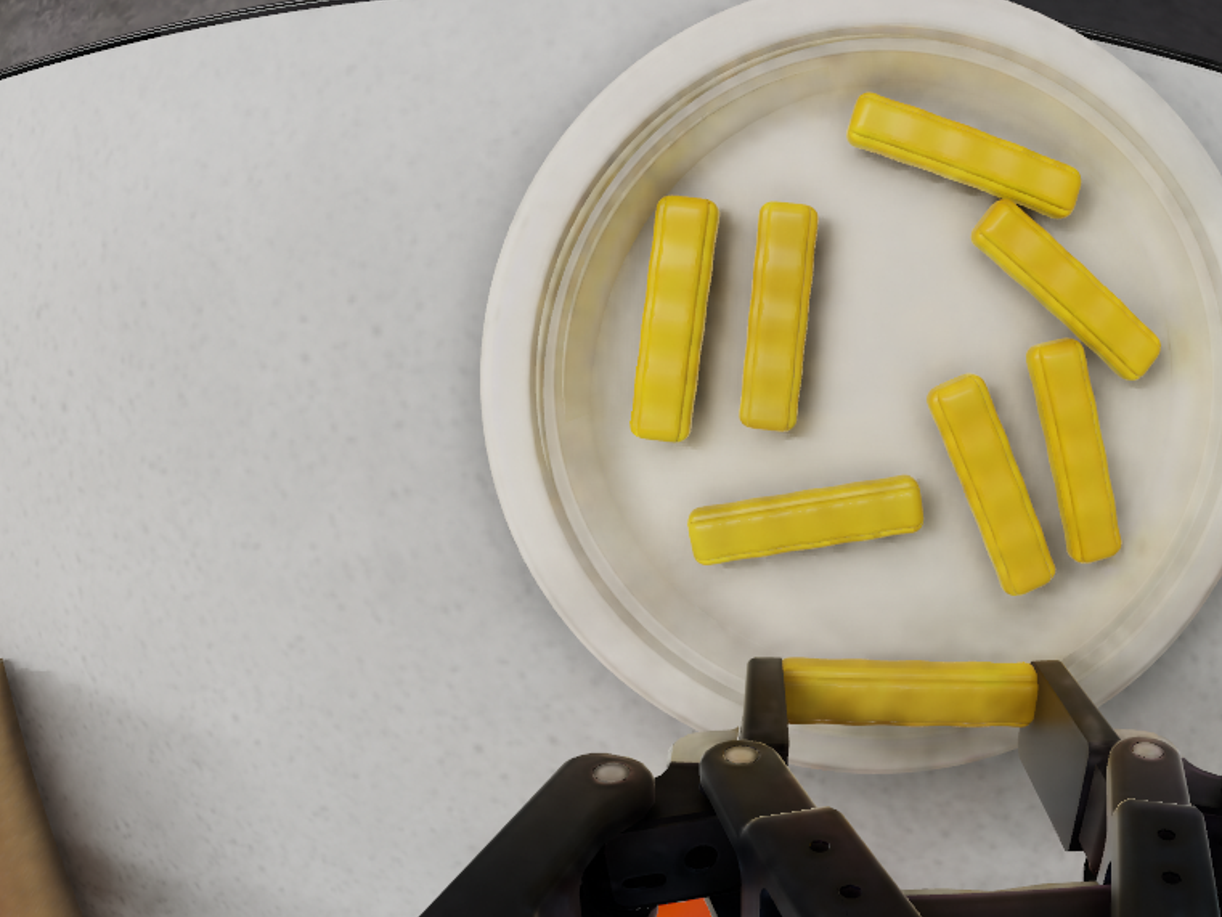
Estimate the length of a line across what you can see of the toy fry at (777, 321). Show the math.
True span ≈ 4.9 cm
Edge pixels: (767, 430), (790, 202)
Span in the image = √((790 - 767)² + (430 - 202)²) = 229 px
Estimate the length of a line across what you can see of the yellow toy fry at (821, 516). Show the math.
True span ≈ 5.2 cm
Edge pixels: (690, 538), (921, 501)
Span in the image = √((921 - 690)² + (538 - 501)²) = 234 px
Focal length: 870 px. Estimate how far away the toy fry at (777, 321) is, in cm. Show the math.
Distance from the camera = focal length · true span / span in the image = 870 · 4.9 / 229 = 18.6 cm
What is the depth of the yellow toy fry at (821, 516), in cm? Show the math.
Distance from the camera = focal length · true span / span in the image = 870 · 5.2 / 234 = 19.3 cm
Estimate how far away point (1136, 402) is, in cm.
18.9
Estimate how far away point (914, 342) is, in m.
0.188
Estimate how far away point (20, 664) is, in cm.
22.7
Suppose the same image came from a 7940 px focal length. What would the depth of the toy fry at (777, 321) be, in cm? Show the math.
Distance from the camera = focal length · true span / span in the image = 7940 · 4.9 / 229 = 169.9 cm
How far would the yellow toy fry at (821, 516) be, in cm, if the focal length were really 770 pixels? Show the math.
Distance from the camera = focal length · true span / span in the image = 770 · 5.2 / 234 = 17.1 cm
